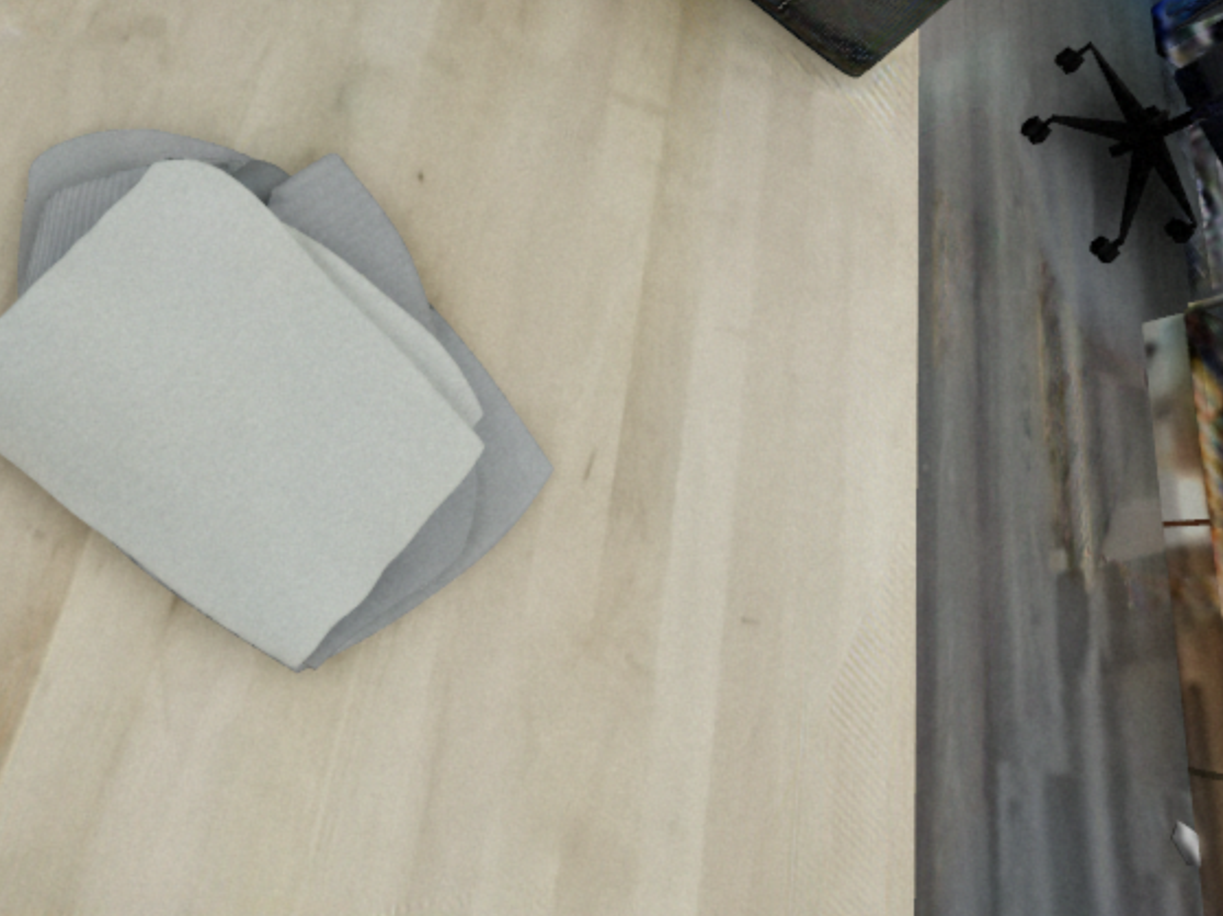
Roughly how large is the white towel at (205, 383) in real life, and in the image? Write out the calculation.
Real size ≈ 18.7 cm
Endpoints: (56, 263), (405, 546)
Apparent size = √((405 − 56)² + (546 − 263)²) = 449 px
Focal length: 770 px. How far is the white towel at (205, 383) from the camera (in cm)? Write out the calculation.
Distance = focal length × real size / apparent size = 770 × 18.7 / 449 = 32.1 cm
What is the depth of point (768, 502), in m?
0.48
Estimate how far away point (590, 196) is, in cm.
49.3
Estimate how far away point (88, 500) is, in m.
0.32
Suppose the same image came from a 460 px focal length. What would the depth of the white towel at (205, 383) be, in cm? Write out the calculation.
Distance = focal length × real size / apparent size = 460 × 18.7 / 449 = 19.2 cm
